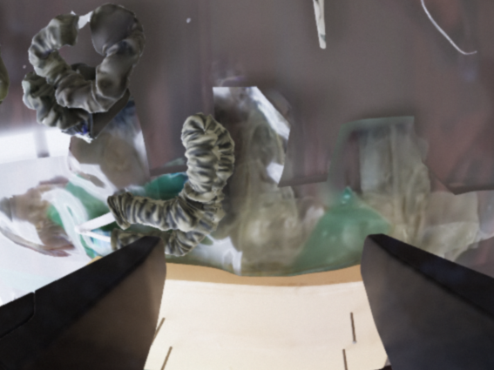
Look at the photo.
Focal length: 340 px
How far apart sideways are the gripper tips and the olive scrunchie located at (x=201, y=198), and in what direction?
=> Left: 0.025 m
How far apart sideways are the gripper tips and point (x=112, y=100), and in what direction?
=> Left: 0.066 m
How far apart sideways are the gripper tips and point (x=118, y=26), and in what direction?
=> Left: 0.064 m
